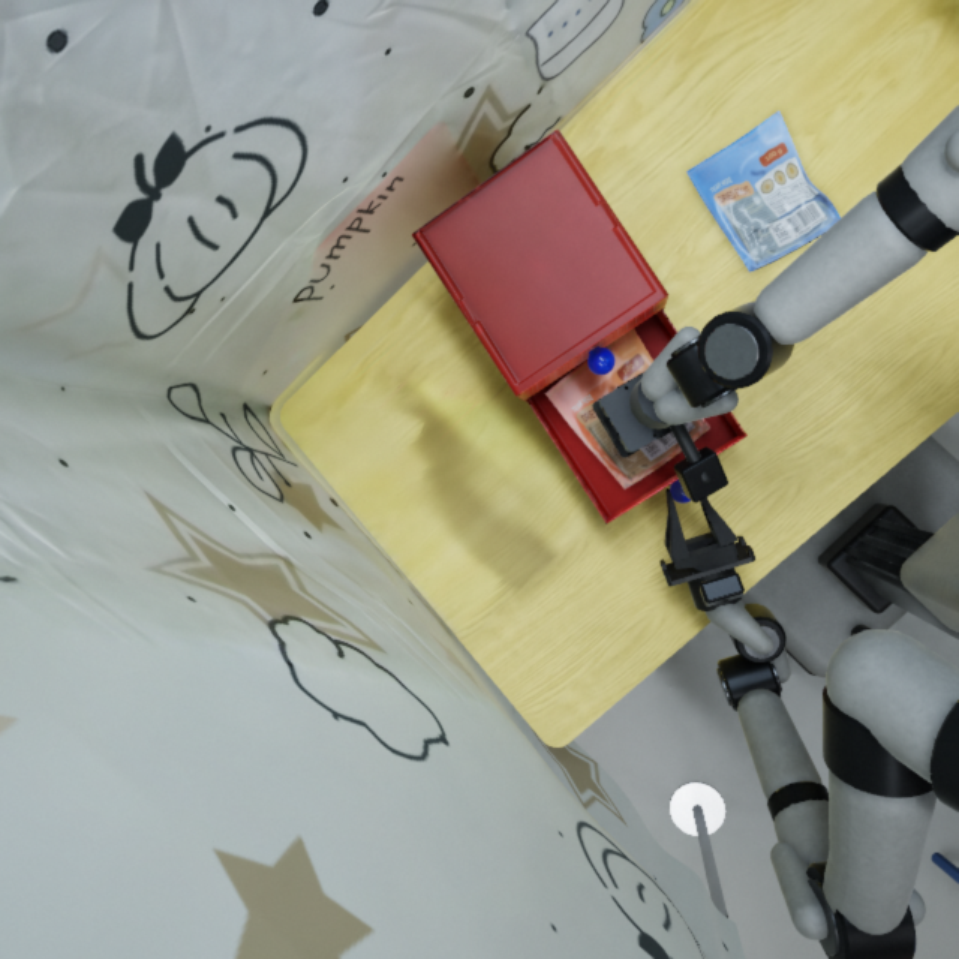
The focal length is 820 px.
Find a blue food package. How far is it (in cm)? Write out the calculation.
Location: (761, 186)
Edges: (733, 142), (796, 250)
Span in the image = sqrt((796 - 733)**2 + (250 - 142)**2) = 125 px
Actual span ~ 15.9 cm
Depth = focal length * actual span / span in the image = 820 * 15.9 / 125 = 104.3 cm
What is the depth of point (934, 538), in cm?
85.0
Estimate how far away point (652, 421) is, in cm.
80.8
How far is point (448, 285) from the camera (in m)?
0.887
